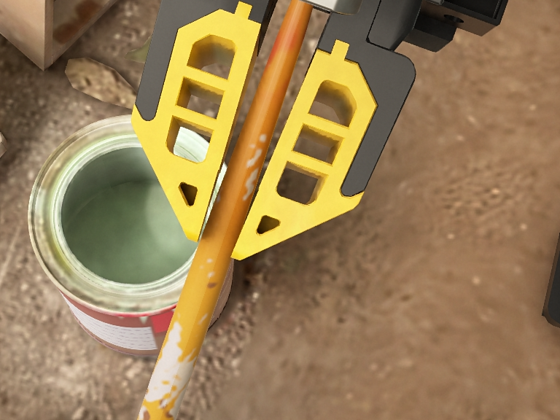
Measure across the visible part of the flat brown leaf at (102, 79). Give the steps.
Actual size ≈ 2.6 cm
Opposite edges: (94, 97), (108, 66)
Size in pixels = √((108 − 94)² + (97 − 66)²) = 34 px
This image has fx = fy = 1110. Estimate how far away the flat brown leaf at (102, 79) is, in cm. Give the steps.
Depth = focal length × actual size / size in pixels = 1110 × 2.6 / 34 = 84.9 cm
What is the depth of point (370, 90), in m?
0.275
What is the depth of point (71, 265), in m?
0.617
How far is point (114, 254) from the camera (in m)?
0.745
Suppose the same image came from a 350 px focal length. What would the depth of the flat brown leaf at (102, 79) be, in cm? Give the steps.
Depth = focal length × actual size / size in pixels = 350 × 2.6 / 34 = 26.8 cm
